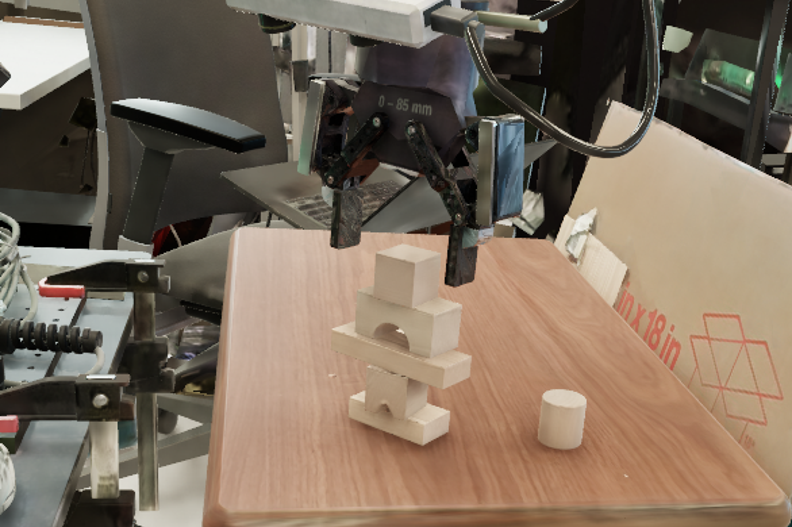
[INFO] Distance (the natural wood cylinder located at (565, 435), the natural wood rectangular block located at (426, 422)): 89 mm
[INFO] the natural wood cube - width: 40 mm
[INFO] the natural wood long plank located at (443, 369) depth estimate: 642 mm
